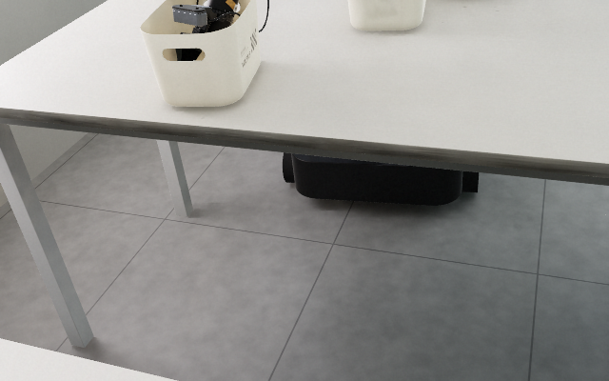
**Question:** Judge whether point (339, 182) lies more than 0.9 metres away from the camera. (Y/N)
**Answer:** Y

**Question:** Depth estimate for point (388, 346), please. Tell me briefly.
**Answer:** 1.65 metres.

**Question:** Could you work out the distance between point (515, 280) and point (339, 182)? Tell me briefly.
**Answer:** Just about 0.61 metres.

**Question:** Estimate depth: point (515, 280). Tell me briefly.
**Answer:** Roughly 1.80 metres from the viewpoint.

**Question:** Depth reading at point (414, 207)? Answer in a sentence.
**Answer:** Its depth is about 2.12 metres.

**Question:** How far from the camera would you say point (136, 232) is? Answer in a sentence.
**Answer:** The camera is 2.15 metres from point (136, 232).

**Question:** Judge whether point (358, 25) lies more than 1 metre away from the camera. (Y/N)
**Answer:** Y

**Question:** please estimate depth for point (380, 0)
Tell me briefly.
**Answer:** 1.35 metres.

